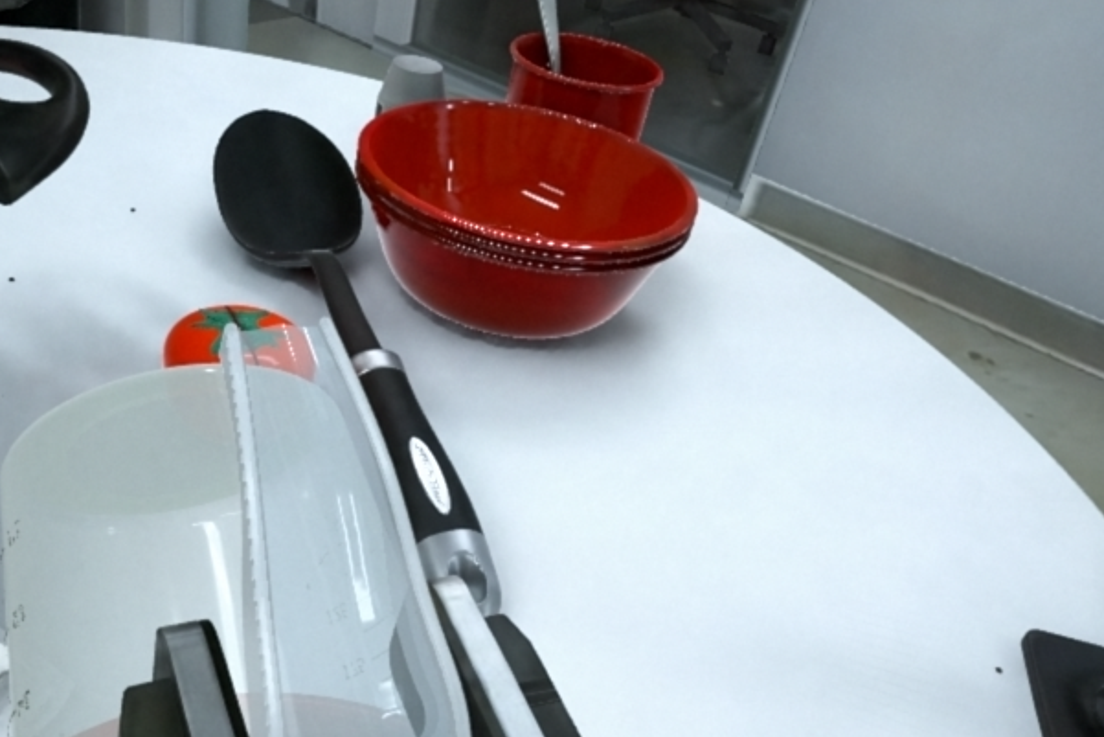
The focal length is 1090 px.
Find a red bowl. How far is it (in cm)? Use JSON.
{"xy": [432, 170], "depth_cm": 56.8}
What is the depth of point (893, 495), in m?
0.467
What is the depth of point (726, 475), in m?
0.460
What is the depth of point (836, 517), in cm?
44.8
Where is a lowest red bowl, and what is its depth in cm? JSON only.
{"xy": [463, 287], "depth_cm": 48.3}
